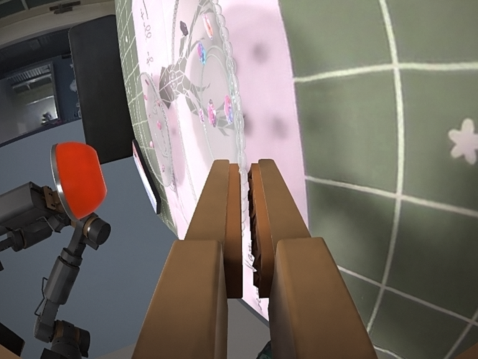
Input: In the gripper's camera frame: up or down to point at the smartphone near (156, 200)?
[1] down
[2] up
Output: 1
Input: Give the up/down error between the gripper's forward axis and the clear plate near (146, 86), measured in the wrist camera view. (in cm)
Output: up 0.5 cm
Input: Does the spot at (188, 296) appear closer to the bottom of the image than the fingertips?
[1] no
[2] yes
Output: 2
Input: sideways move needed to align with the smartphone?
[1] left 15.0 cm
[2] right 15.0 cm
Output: 1
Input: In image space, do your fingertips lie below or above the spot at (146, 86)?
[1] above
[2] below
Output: 2
